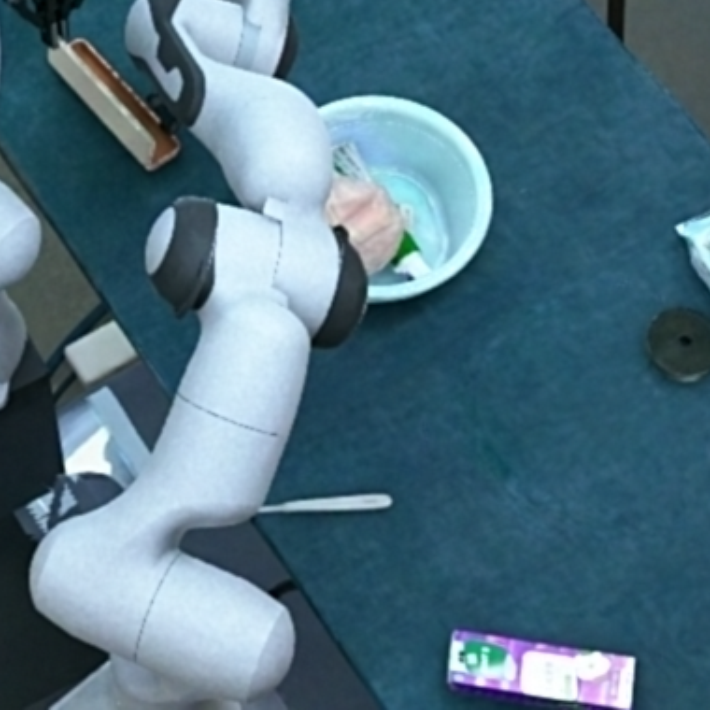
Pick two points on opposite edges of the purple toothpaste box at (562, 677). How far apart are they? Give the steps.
True size: about 18.9 cm
Edges: (446, 660), (631, 688)
Size in pixels = sqrt((631 - 446)^2 + (688 - 660)^2) = 187 px
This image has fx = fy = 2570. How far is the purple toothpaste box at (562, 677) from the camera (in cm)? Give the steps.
Distance from the camera = focal length * true size / size in pixels = 2570 * 18.9 / 187 = 259.7 cm
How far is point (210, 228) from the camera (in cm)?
241.3
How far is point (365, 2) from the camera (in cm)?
317.1
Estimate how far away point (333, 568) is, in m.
2.769
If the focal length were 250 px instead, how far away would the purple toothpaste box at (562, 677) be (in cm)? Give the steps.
Distance from the camera = focal length * true size / size in pixels = 250 * 18.9 / 187 = 25.3 cm
